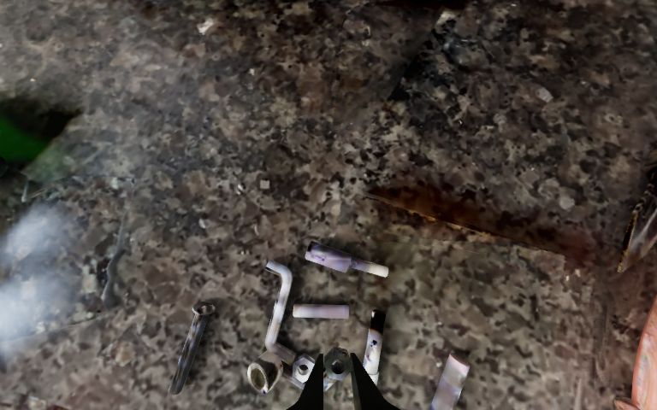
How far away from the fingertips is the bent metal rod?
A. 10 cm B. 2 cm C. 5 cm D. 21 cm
C
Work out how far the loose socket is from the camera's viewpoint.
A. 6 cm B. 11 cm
B
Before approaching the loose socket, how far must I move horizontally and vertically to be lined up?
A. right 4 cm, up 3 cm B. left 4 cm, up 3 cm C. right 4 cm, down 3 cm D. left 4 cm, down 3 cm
D
